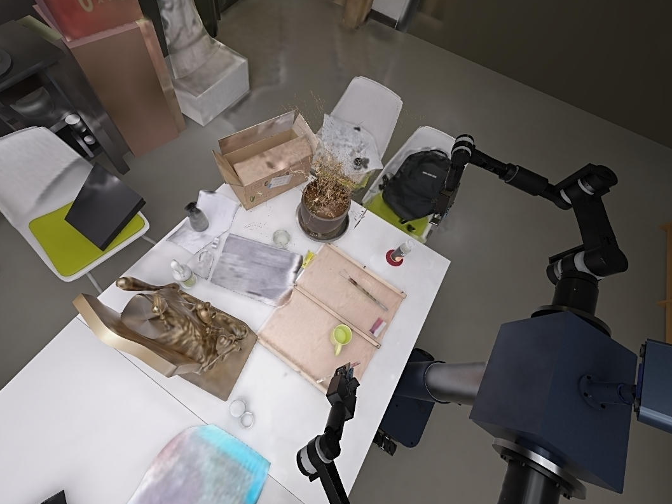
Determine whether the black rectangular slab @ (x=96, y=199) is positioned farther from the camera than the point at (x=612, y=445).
Yes.
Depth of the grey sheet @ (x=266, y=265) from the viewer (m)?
1.34 metres.
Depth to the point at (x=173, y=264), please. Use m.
1.04 metres.
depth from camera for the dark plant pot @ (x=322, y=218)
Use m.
1.28 metres.
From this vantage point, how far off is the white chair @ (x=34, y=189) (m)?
1.40 metres.
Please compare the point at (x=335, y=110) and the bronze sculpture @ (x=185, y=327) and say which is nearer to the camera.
The bronze sculpture @ (x=185, y=327).
